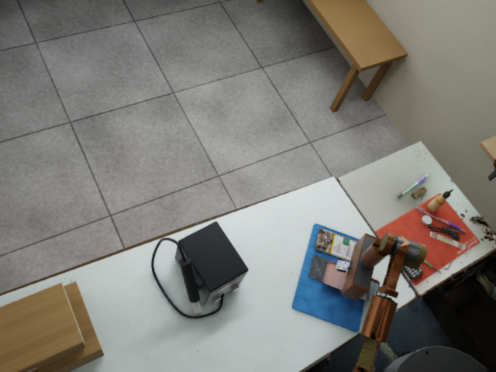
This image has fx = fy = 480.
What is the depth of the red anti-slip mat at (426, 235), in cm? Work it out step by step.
True size ≈ 20.0 cm
Edges: (410, 210), (446, 264)
Size in pixels = √((446 - 410)² + (264 - 210)²) = 65 px
Depth = focal length × true size / size in pixels = 480 × 20.0 / 65 = 147.7 cm
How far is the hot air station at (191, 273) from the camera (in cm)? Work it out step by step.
True size ≈ 23.3 cm
Edges: (162, 293), (233, 246)
Size in pixels = √((233 - 162)² + (293 - 246)²) = 85 px
Depth = focal length × true size / size in pixels = 480 × 23.3 / 85 = 131.6 cm
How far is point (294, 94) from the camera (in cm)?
297.5
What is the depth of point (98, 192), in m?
2.43
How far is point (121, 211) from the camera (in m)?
2.40
